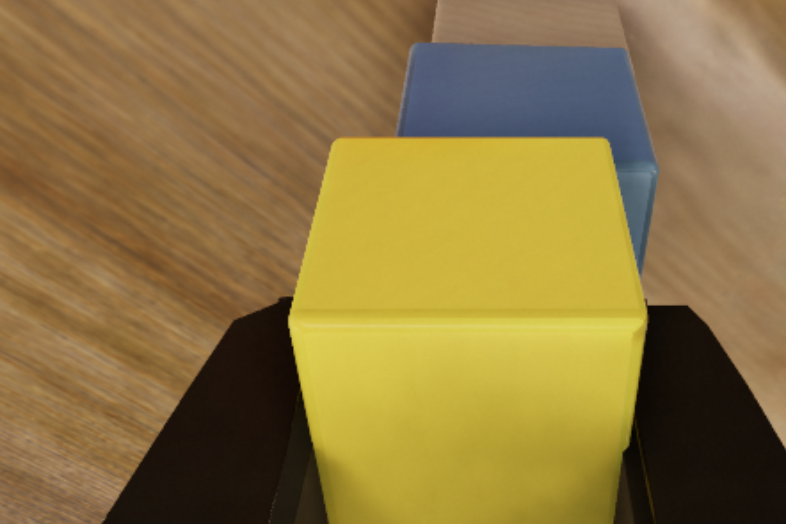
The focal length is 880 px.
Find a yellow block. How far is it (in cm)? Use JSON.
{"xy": [468, 285], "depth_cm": 7.4}
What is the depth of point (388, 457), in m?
0.08
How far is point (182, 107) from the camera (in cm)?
16.0
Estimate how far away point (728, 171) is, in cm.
16.9
